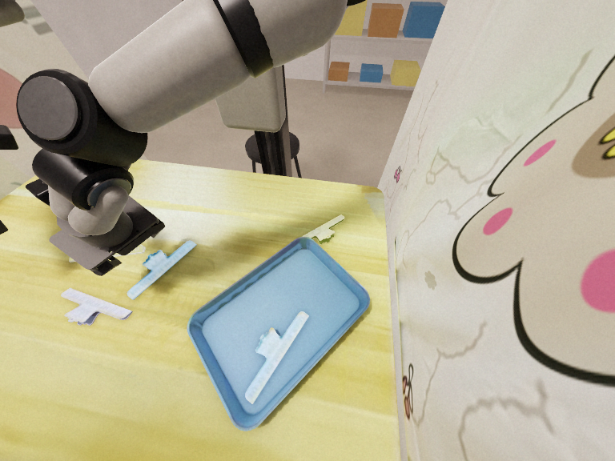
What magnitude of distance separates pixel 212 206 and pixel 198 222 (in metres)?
0.06

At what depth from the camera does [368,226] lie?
487 mm

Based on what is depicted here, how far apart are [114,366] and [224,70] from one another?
1.472 ft

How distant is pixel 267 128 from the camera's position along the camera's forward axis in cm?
55.7

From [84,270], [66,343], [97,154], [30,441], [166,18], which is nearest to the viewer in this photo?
[166,18]

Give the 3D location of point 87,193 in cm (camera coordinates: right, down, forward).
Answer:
(-21.3, -3.6, 19.8)

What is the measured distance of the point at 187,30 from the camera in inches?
5.88

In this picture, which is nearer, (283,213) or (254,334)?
(254,334)

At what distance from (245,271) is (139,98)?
0.32m

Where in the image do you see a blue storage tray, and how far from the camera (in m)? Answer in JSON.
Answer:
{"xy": [306, 276], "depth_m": 0.411}

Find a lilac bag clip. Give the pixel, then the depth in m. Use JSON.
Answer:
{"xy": [90, 311], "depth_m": 0.361}

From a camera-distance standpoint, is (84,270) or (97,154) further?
(84,270)

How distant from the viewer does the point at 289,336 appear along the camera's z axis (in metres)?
0.34

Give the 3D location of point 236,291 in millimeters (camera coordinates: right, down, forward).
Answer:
(-131, 114, 380)

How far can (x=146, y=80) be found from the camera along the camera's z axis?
15.9 cm

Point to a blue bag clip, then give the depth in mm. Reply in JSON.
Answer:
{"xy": [158, 264], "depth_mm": 416}

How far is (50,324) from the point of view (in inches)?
14.17

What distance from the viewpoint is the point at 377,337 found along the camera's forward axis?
1.149 feet

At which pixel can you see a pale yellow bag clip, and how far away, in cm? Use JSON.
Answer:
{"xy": [323, 230], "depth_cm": 46.5}

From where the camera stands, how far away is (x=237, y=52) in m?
0.16
